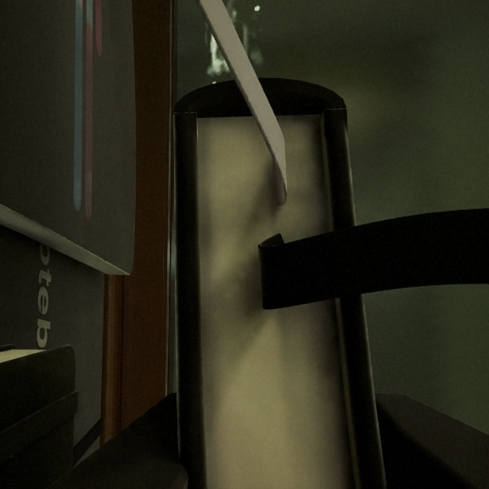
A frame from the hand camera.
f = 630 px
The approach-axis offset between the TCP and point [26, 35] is 0.09 m.
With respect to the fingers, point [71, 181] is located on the left.
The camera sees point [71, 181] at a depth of 0.18 m.
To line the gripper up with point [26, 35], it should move 0.05 m left and 0.05 m up.
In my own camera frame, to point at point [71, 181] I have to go up.
